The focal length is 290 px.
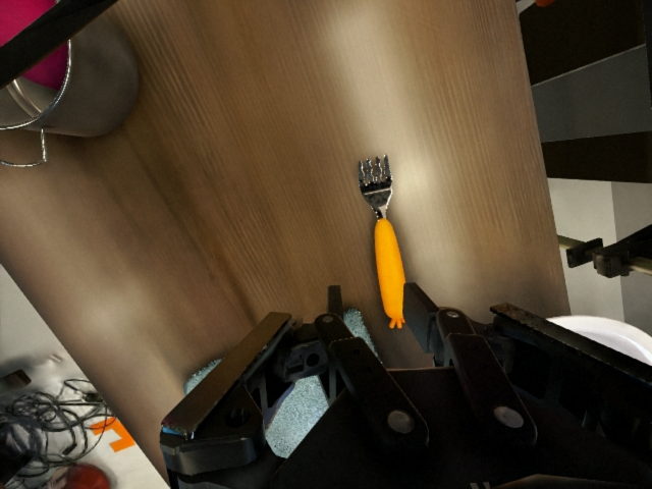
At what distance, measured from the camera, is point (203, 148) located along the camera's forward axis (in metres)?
0.225

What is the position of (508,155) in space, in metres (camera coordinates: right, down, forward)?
(0.149, -0.073, 0.239)

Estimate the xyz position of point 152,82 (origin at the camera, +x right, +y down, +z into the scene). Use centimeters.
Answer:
(-12.6, -11.8, 21.2)

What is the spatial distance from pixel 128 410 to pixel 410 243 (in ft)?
1.021

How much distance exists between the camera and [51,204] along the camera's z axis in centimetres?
23.0

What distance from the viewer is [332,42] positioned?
0.693 ft

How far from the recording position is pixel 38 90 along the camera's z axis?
20.9 centimetres

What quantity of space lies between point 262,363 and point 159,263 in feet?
0.636

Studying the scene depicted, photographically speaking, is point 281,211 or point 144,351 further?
point 144,351

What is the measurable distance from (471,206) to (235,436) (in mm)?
244

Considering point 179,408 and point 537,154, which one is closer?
point 179,408

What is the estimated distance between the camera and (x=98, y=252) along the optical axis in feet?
0.795

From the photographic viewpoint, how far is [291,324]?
0.387 ft

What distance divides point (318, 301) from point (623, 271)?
288mm

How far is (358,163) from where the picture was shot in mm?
227

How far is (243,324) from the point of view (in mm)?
267

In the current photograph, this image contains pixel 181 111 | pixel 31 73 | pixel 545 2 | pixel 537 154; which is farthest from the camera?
pixel 545 2
